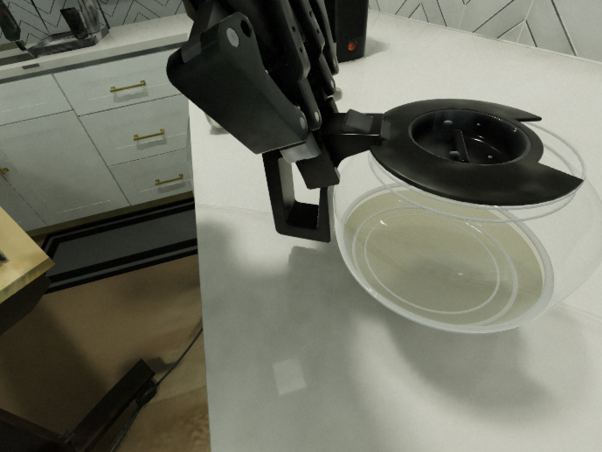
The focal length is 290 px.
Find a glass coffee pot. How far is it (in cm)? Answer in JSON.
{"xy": [443, 188], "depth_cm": 11.7}
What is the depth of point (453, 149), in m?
0.148
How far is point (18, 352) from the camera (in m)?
1.181
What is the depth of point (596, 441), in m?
0.140
